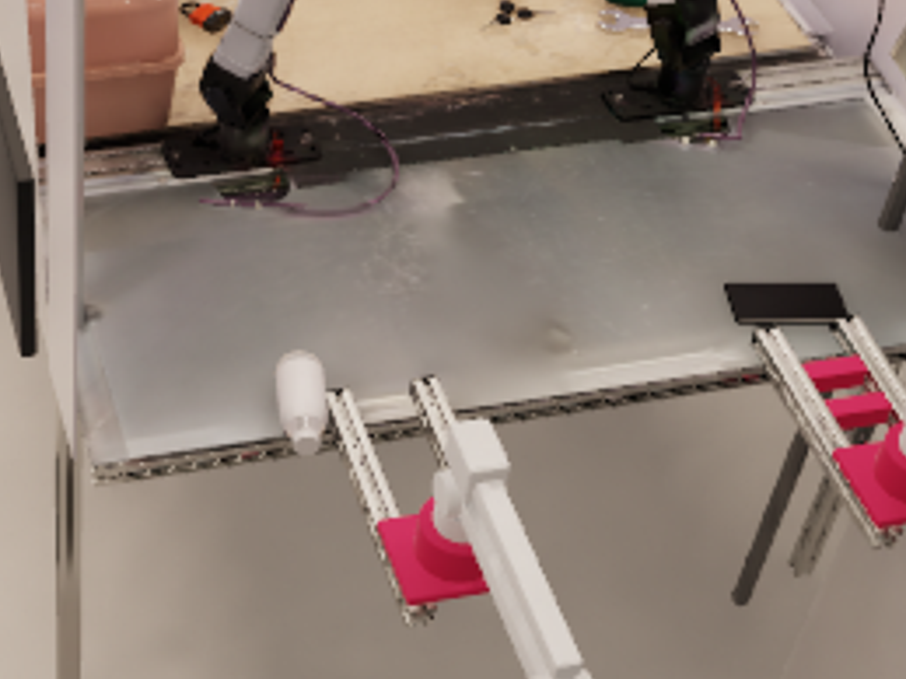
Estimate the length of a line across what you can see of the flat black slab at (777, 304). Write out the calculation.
Physical size: about 13.9 cm
Opposite edges: (731, 304), (845, 304)
Apparent size = 845 - 731 = 114 px
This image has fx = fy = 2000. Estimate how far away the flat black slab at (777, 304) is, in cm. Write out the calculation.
Distance from the camera = focal length * physical size / apparent size = 2000 * 13.9 / 114 = 243.9 cm
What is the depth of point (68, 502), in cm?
259.6
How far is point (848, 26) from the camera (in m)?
2.828
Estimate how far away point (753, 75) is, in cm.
263.6
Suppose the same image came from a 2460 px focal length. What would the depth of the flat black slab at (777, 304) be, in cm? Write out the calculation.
Distance from the camera = focal length * physical size / apparent size = 2460 * 13.9 / 114 = 299.9 cm
